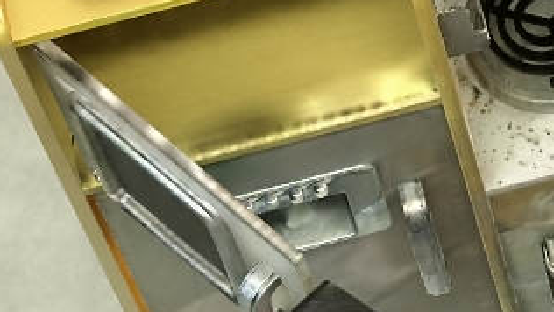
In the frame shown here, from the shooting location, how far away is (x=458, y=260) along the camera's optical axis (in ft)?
12.50

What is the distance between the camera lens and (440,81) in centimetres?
349.0

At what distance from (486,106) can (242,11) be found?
0.24 m

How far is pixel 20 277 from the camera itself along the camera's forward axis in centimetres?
432.9

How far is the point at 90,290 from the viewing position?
431.5 centimetres

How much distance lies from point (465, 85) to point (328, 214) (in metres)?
0.14

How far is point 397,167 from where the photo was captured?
11.893 feet

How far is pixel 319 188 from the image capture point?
3.61 m

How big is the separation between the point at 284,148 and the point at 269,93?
0.04 metres

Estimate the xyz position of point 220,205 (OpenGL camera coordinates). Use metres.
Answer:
(-0.037, -0.032, -3.257)

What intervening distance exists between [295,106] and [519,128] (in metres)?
0.24

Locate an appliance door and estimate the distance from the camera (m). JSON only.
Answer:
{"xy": [283, 270], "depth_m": 3.267}

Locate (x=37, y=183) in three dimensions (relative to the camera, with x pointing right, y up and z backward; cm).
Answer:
(-20.7, -2.3, -436.1)

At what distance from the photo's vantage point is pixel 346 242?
3.73 meters

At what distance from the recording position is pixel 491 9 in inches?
146.63
